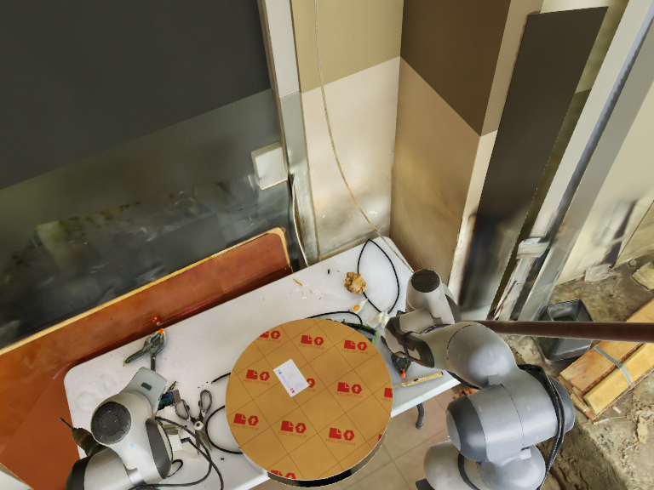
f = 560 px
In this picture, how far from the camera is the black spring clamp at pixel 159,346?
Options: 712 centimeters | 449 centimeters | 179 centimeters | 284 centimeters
179 centimeters

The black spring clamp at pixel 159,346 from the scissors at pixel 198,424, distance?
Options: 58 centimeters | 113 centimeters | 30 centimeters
30 centimeters

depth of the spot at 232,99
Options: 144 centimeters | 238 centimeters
144 centimeters

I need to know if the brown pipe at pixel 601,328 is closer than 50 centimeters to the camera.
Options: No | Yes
No

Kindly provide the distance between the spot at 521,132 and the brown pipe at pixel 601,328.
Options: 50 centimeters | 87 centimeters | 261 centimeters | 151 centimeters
50 centimeters

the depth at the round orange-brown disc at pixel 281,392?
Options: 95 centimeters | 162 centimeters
162 centimeters

